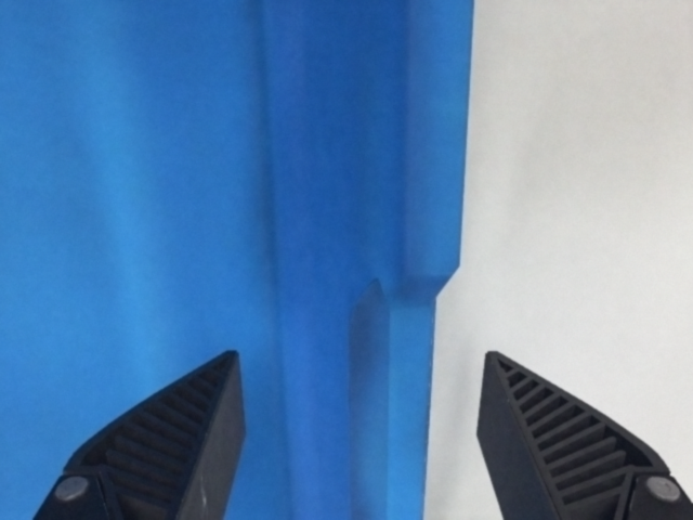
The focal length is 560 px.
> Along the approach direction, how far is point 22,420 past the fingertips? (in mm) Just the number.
20
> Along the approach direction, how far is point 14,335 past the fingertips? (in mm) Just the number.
20
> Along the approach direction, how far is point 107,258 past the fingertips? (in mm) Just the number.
26
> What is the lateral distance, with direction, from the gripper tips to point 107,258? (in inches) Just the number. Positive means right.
-2.9
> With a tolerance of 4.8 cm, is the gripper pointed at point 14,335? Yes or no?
No.
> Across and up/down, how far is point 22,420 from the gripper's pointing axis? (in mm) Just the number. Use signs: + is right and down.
[-107, 29]
